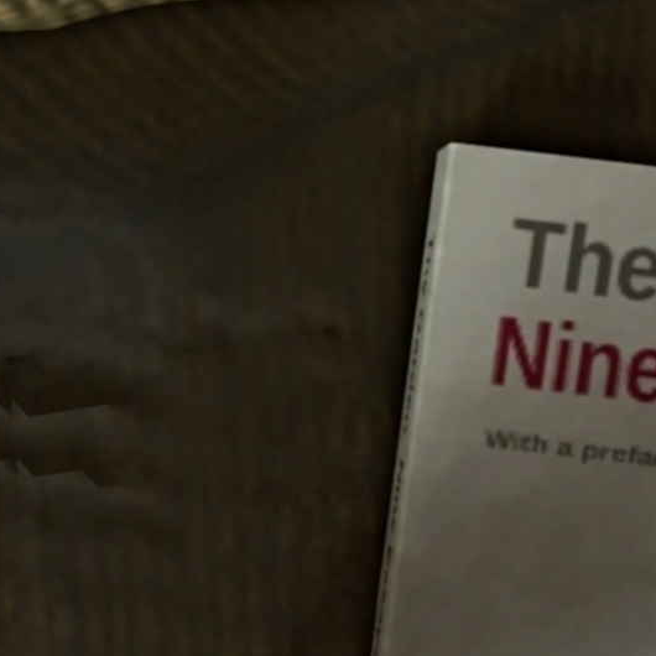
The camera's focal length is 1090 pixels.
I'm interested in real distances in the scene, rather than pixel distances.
spatial distance the spot at pixel column 289, row 37 to the spot at pixel column 494, row 488: 6cm
depth of the spot at pixel column 494, row 488: 13cm
distance from the spot at pixel column 441, row 447 to the spot at pixel column 555, row 560: 2cm
the spot at pixel column 598, row 457 to the spot at pixel column 203, row 334 dist: 5cm
the spot at pixel column 598, row 457 z distance from camera: 13cm
depth reading for the spot at pixel column 441, row 447: 13cm
